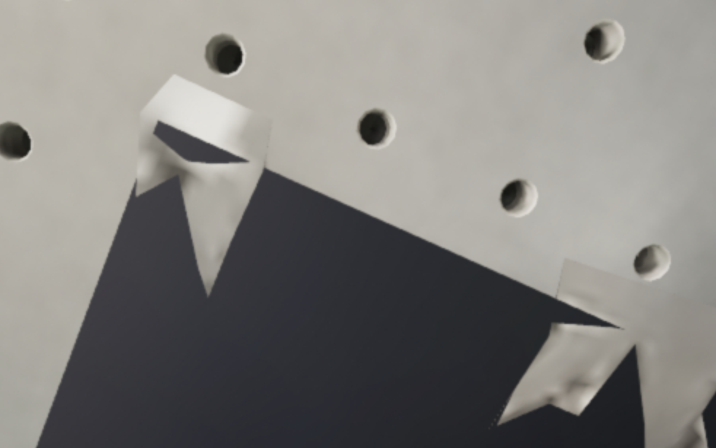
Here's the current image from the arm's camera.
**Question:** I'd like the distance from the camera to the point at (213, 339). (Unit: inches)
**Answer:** 4.0 in

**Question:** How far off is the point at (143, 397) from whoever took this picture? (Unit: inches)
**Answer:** 4.0 in

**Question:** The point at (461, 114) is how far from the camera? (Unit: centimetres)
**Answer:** 9.9 cm

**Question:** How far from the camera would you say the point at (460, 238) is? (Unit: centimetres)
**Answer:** 10.2 cm

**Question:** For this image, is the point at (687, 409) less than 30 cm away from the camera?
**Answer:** Yes

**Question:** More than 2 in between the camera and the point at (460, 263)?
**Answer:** Yes

